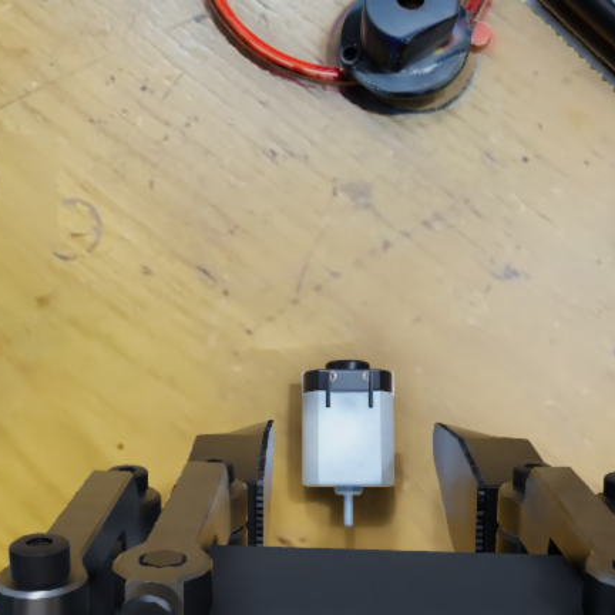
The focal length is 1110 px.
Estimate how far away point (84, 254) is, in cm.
26.1
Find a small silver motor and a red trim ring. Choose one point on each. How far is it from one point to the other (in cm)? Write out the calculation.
Small silver motor: pixel (362, 397), depth ≈ 23.8 cm
Red trim ring: pixel (340, 73), depth ≈ 26.2 cm
Difference across the image ≈ 7.5 cm
Depth difference = 26.2 - 23.8 = 2.4 cm
Total distance = sqrt(difference across the image^2 + depth difference^2) = sqrt(7.5^2 + 2.4^2) = 7.9 cm
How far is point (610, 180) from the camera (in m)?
0.261
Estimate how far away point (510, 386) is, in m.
0.253
